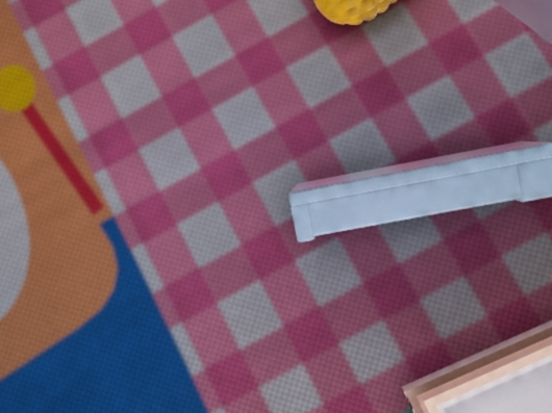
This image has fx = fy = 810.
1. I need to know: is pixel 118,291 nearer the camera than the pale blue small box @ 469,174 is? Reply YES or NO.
NO
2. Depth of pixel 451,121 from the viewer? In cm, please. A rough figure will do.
26 cm from the camera.
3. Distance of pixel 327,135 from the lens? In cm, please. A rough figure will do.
About 27 cm from the camera.
